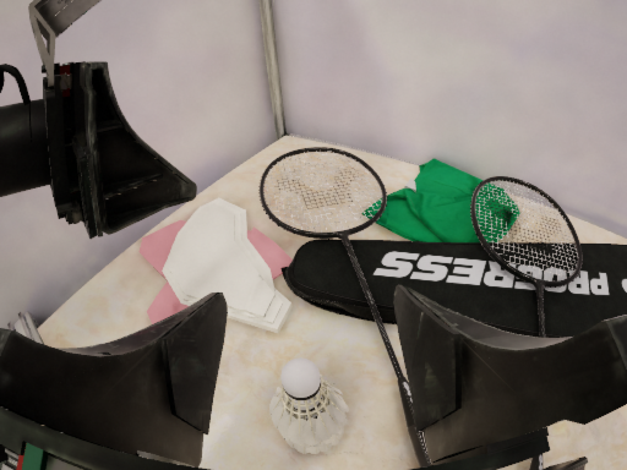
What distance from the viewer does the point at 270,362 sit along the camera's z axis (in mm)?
344

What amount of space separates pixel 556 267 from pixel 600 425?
0.233 m

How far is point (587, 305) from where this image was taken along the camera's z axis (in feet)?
1.045

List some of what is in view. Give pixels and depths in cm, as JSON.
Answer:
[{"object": "pink cloth", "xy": [158, 246], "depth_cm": 49.4}, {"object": "black badminton racket", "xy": [573, 277], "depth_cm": 34.3}, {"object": "white cloth", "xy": [200, 251], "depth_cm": 45.7}, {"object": "white shuttlecock", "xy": [304, 376], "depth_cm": 19.1}]

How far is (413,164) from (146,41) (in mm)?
582

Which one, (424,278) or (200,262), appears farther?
(200,262)

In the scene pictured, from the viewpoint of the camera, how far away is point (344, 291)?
0.382 metres

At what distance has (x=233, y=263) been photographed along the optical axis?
43.7cm

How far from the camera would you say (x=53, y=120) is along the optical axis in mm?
128

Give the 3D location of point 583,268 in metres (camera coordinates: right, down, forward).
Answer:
(0.407, 0.051, 0.365)

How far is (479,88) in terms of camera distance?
49.9 cm

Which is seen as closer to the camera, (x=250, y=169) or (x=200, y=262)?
(x=200, y=262)

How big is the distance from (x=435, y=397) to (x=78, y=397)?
0.332 ft

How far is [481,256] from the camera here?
1.331 feet

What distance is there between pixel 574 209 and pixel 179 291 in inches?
28.79

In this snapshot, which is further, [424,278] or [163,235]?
[163,235]

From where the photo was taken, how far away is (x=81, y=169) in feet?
0.452

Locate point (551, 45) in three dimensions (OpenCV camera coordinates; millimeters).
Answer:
(398, -316, 369)
